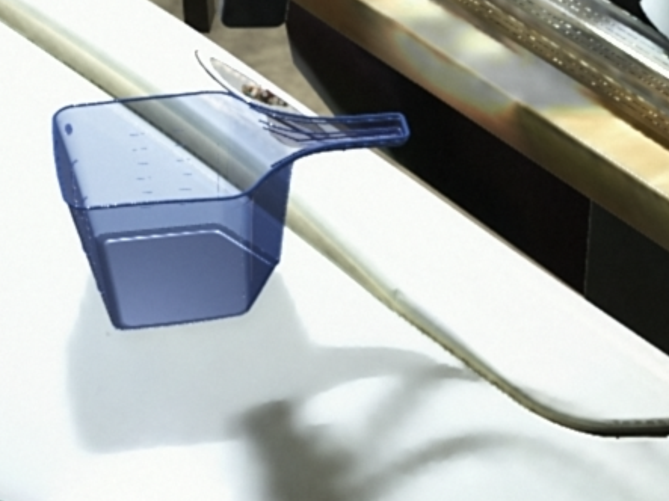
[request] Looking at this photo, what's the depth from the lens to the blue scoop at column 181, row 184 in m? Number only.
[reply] 0.915
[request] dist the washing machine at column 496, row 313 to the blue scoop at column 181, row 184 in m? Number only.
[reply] 0.134
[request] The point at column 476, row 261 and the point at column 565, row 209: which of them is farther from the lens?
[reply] point at column 565, row 209
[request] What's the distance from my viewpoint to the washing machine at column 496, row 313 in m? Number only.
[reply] 0.942
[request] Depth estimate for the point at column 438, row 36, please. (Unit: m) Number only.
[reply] 1.239
